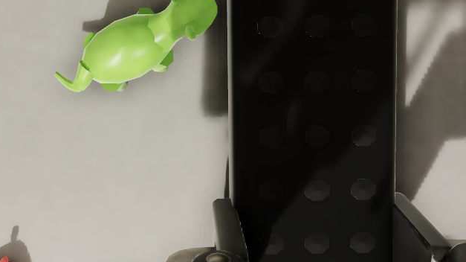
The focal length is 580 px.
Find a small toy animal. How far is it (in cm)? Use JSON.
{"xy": [131, 46], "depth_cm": 14.6}
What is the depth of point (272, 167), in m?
0.151
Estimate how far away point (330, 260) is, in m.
0.153
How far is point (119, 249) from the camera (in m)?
0.178
